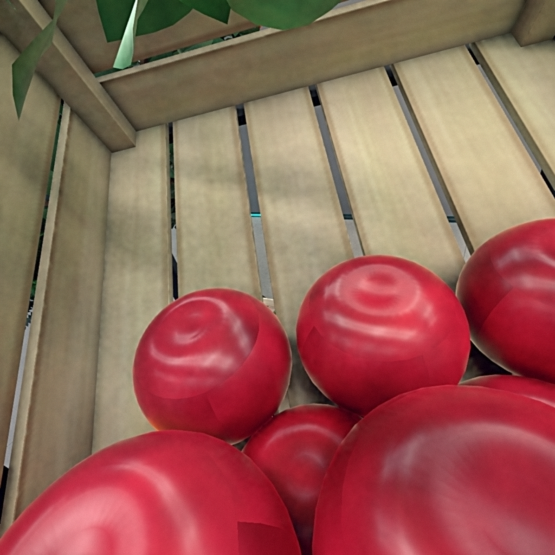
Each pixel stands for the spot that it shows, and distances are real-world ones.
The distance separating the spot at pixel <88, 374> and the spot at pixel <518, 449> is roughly 9.8in.
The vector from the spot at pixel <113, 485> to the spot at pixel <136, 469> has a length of 0.2in.
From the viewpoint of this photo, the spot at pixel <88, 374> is 8.9in away.
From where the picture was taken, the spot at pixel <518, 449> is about 2.6in away.
